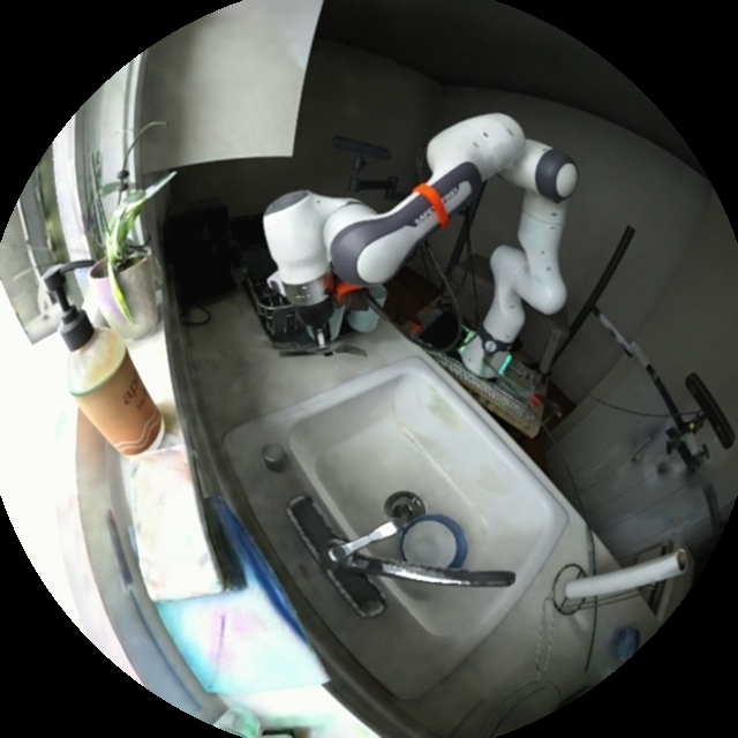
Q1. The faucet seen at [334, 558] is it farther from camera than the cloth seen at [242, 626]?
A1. yes

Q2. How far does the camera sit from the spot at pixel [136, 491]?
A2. Seen from the camera, the spot at pixel [136, 491] lies at a depth of 5.6 in.

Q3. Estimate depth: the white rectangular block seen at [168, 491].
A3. The white rectangular block seen at [168, 491] is at a depth of 6.0 in.

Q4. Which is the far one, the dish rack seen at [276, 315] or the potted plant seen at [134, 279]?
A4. Of the dish rack seen at [276, 315] and the potted plant seen at [134, 279], the more distant from the viewpoint is the dish rack.

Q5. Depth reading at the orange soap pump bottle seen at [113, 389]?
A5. As far as I can tell, the orange soap pump bottle seen at [113, 389] is 5.1 in from the camera.

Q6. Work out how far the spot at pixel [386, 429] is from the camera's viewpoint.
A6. Along the camera's viewing axis, the spot at pixel [386, 429] is 31.0 in out.

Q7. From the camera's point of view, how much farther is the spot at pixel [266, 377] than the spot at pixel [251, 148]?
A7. The depth of the spot at pixel [266, 377] exceeds that of the spot at pixel [251, 148] by 10.0 in.

